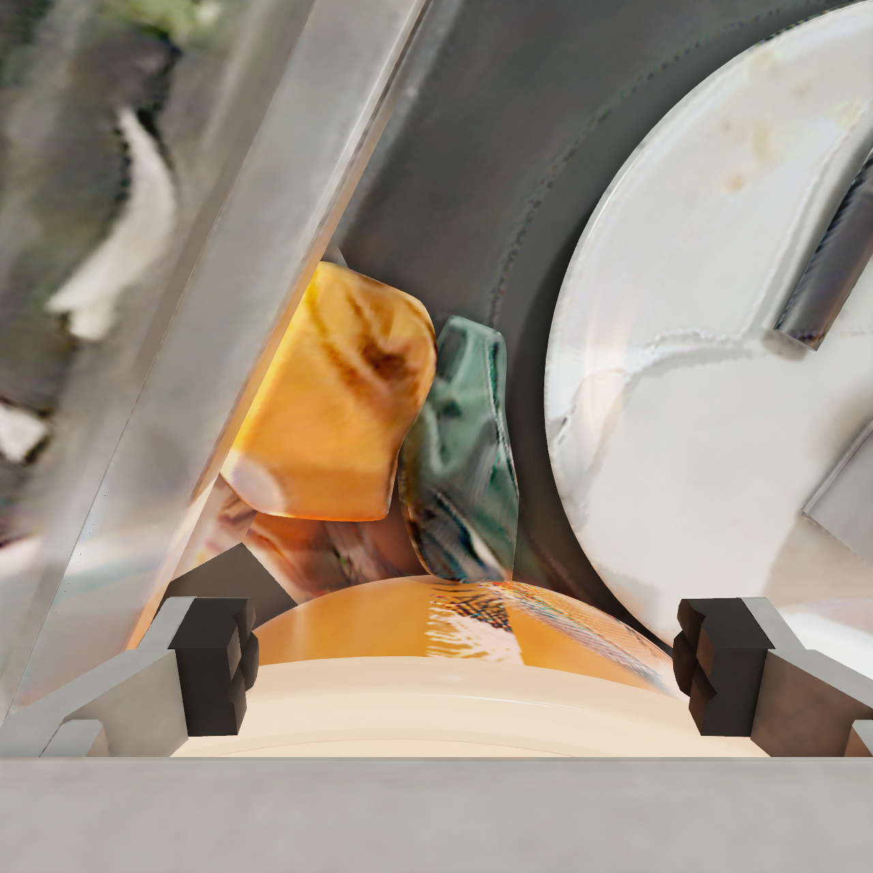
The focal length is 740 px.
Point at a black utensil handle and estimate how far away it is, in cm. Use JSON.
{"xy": [825, 294], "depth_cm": 27.5}
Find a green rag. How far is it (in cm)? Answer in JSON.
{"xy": [472, 431], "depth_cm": 28.6}
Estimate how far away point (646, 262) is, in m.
0.27
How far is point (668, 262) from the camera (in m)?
0.28
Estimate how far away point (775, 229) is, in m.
0.28
